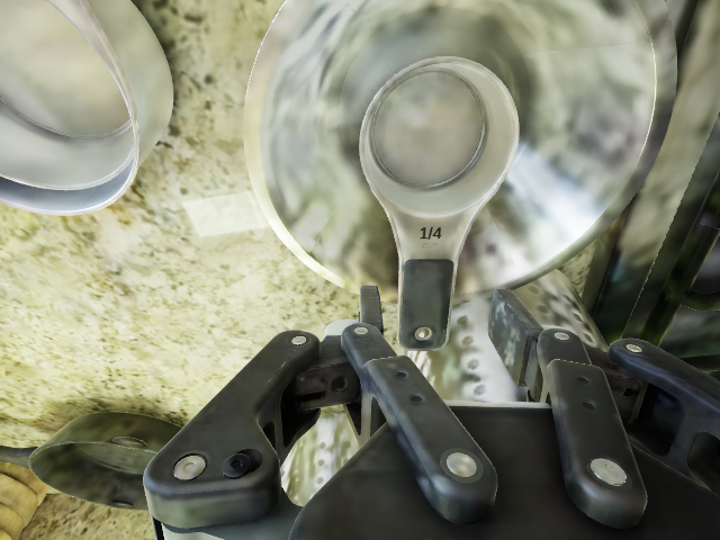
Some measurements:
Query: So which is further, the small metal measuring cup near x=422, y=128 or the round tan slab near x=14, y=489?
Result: the round tan slab
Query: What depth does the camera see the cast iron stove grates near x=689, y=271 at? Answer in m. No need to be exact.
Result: 0.21 m
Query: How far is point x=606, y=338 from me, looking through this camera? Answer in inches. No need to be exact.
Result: 10 in
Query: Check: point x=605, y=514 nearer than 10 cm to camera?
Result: yes
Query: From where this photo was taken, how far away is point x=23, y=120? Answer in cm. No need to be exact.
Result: 17 cm
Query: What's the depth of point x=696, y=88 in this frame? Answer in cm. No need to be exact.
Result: 16 cm
